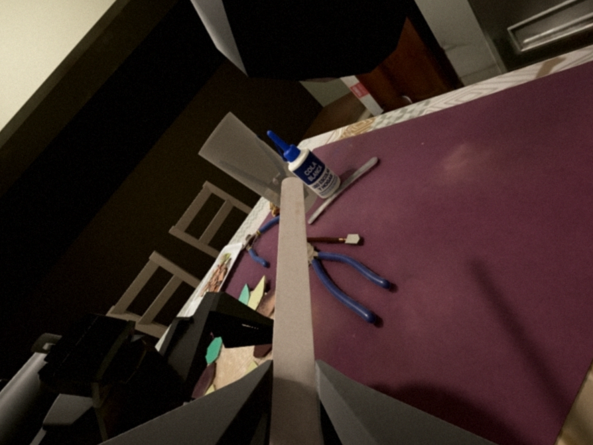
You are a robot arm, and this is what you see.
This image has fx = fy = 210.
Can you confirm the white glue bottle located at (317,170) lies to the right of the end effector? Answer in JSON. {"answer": true}
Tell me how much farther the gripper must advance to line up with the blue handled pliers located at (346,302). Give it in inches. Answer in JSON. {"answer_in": 6.3}
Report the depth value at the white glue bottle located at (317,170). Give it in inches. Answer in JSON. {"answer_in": 16.1}
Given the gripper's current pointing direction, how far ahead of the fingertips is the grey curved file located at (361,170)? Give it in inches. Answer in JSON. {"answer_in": 11.2}
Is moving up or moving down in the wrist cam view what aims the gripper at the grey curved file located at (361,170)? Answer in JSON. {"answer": "up"}
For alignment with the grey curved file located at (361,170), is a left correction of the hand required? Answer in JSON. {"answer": false}
